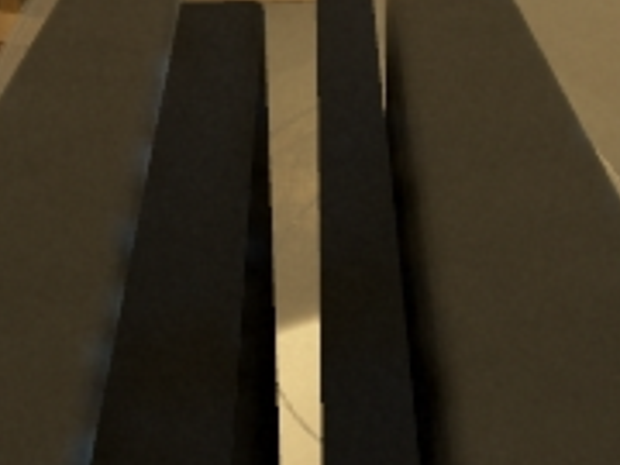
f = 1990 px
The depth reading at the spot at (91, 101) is 0.060 metres.
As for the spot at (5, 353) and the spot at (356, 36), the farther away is the spot at (356, 36).
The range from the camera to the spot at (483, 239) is 0.050 metres.
